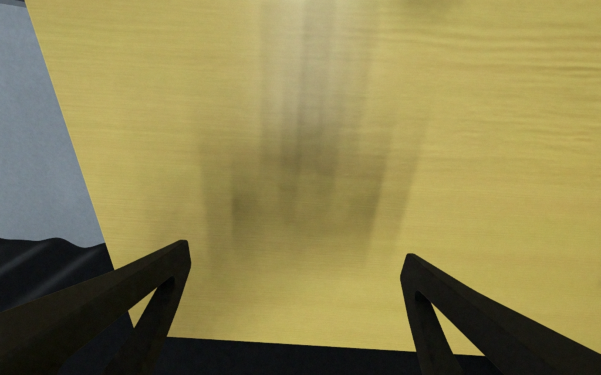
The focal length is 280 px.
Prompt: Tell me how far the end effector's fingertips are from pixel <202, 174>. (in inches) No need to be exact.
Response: approx. 6 inches

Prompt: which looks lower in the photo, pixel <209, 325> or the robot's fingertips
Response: pixel <209, 325>

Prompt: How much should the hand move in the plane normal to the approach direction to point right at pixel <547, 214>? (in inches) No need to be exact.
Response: 8 inches right; 2 inches down

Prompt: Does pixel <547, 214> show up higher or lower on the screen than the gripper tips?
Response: higher

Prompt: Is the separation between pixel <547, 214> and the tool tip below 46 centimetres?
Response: yes

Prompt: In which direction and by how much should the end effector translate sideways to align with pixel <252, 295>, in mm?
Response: 52 millimetres left

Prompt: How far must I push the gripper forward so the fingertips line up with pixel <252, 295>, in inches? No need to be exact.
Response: approx. 5 inches

